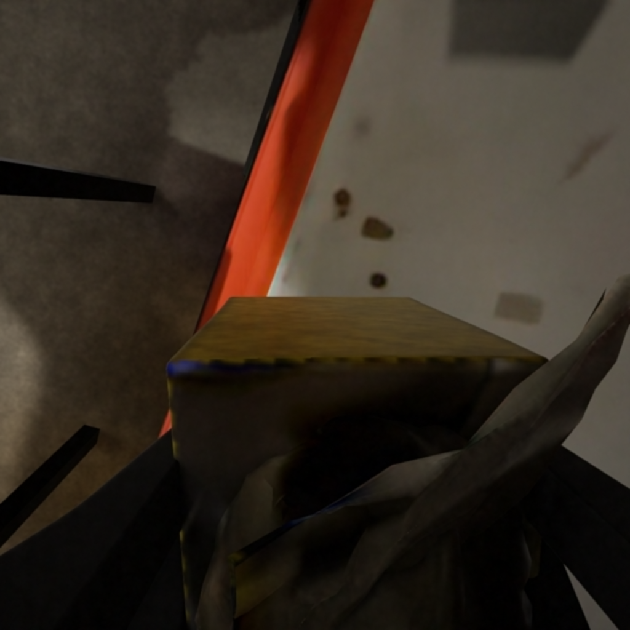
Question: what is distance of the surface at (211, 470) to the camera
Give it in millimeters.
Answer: 72 mm from the camera.

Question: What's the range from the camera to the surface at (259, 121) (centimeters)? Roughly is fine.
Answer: I'd say 61 cm.

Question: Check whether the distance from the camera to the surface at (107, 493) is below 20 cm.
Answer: yes

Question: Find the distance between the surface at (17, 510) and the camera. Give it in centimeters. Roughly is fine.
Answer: About 66 cm from the camera.

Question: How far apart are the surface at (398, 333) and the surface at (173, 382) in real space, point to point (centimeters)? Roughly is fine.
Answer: They're about 4 cm apart.

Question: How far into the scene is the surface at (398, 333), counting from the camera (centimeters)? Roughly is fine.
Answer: 9 cm from the camera.

